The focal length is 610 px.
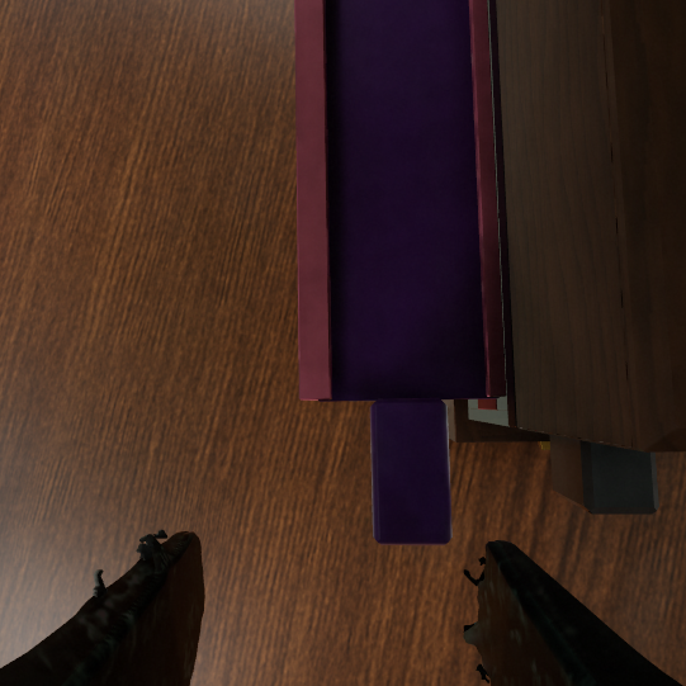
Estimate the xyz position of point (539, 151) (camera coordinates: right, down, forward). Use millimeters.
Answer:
(26, -25, 82)

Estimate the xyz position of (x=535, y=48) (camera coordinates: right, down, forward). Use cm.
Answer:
(2.6, -3.9, 8.2)

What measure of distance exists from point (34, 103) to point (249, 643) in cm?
22.7

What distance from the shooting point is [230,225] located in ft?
0.765

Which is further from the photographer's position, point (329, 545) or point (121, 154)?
point (121, 154)

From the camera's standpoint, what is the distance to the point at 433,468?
0.108 m

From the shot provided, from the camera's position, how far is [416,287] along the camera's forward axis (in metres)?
0.117

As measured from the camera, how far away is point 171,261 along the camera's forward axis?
233 millimetres

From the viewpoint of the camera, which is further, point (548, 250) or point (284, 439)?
point (284, 439)

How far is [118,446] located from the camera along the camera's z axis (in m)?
0.228

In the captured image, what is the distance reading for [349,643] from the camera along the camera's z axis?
0.704 ft

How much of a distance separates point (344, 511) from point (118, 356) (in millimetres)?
103

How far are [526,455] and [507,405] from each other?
4.64 inches

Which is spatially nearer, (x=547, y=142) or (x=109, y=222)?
(x=547, y=142)

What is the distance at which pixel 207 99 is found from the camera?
239 millimetres

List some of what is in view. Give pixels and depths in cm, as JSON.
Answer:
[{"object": "pink open-top container", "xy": [316, 322], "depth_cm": 11.4}]

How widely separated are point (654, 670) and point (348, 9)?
122 mm

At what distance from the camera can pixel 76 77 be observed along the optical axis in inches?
9.62
